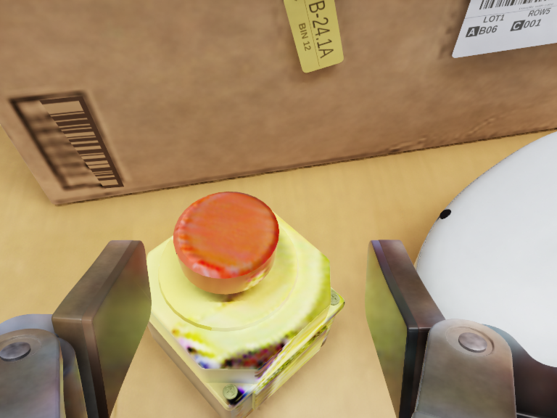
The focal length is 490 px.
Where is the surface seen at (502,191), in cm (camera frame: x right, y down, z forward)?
(10.3, -0.8, 22.2)

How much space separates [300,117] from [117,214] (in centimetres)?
13.1

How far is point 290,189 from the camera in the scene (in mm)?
320

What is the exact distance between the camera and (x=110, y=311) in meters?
0.094

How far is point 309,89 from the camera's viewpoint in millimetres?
274

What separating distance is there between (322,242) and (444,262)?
0.096m

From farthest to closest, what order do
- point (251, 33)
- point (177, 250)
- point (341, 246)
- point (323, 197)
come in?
point (323, 197), point (341, 246), point (251, 33), point (177, 250)

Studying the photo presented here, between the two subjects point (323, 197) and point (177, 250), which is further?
point (323, 197)

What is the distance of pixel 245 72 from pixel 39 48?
0.098 metres

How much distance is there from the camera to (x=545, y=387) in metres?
0.073

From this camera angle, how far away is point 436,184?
322 mm

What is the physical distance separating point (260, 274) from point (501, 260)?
102mm

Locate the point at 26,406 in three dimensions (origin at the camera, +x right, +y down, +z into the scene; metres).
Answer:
(-0.033, 0.026, 0.063)

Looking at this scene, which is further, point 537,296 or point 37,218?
point 37,218

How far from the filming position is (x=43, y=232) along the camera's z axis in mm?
301

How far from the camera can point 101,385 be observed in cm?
8.9

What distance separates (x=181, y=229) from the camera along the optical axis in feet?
0.602
